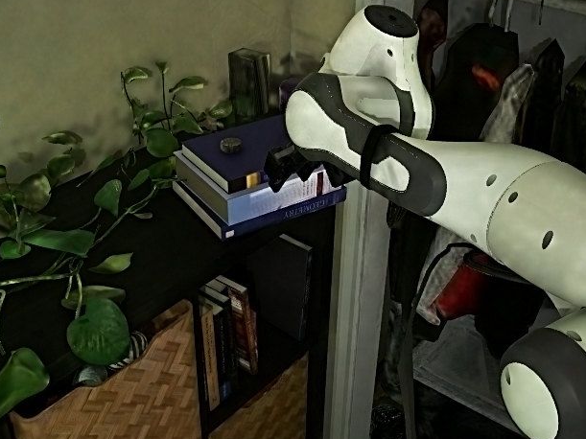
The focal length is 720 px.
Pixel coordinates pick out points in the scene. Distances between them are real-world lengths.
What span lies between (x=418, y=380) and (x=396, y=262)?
0.47 m

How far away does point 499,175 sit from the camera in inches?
25.79

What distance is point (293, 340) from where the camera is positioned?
155.9 cm

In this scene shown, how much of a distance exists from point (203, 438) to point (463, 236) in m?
0.83

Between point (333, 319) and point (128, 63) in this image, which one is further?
point (333, 319)

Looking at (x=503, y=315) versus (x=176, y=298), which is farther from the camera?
(x=503, y=315)

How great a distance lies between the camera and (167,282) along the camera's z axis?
1121 millimetres

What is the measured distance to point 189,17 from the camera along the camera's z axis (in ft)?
4.90

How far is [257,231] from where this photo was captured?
1.24 meters

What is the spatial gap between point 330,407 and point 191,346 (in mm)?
1249

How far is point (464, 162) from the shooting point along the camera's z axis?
2.217 ft

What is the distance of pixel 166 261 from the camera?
1.17m

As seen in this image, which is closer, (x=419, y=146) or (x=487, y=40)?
(x=419, y=146)

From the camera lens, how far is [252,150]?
127.4cm

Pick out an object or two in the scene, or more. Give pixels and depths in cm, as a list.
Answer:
- green trailing plant [92,345]: 100.7 cm
- tan book [208,326]: 127.9 cm
- blue book [218,226]: 121.5 cm

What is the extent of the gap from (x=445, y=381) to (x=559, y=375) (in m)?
2.00

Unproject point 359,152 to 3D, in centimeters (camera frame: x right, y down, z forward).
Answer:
(6.8, -6.9, 74.6)

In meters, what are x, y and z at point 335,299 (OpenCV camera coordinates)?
(0.122, 0.231, 2.086)
